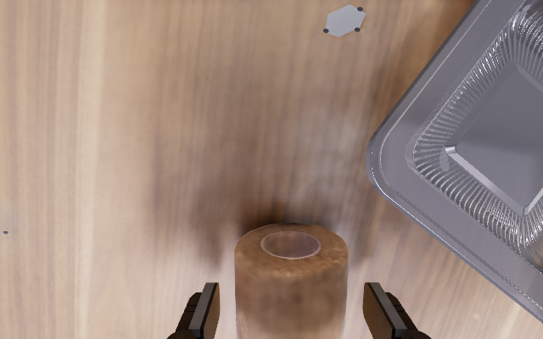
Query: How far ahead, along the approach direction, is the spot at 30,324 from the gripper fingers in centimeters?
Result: around 2.0 centimeters
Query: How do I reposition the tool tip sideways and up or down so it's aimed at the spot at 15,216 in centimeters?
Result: 16.9 centimeters to the left, 3.8 centimeters up
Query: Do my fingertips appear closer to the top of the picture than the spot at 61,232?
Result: no
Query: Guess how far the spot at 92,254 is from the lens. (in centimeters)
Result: around 18.4 centimeters
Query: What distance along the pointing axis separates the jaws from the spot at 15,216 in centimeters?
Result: around 2.0 centimeters
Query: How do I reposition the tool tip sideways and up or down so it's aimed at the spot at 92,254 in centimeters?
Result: 12.5 centimeters to the left, 1.3 centimeters up
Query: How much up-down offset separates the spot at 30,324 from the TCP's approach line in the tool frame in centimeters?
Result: 3.8 centimeters down
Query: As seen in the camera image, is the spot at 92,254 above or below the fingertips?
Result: above
